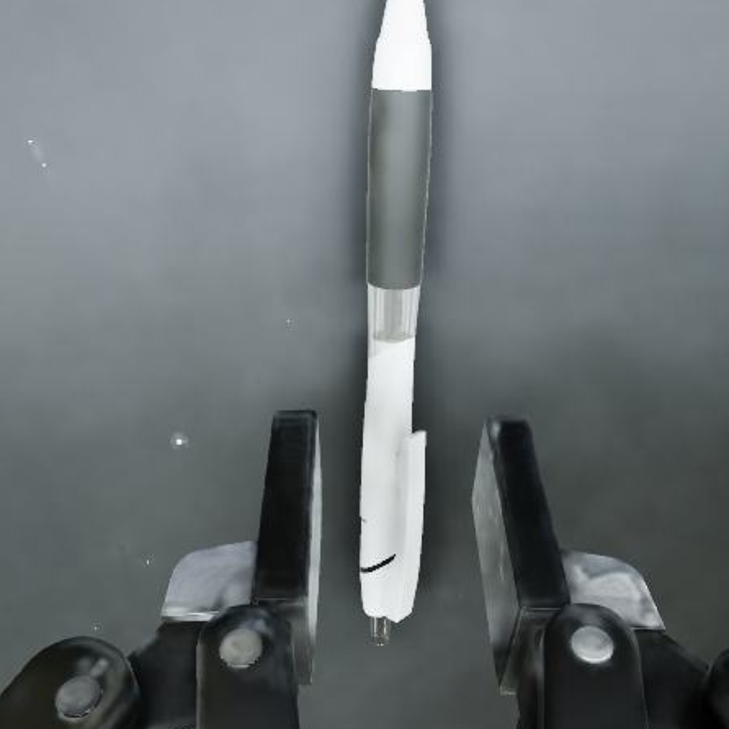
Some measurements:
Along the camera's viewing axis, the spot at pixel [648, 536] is 0.187 metres out.
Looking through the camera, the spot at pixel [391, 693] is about 0.203 metres away.
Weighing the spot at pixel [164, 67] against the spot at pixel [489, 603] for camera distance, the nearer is the spot at pixel [489, 603].
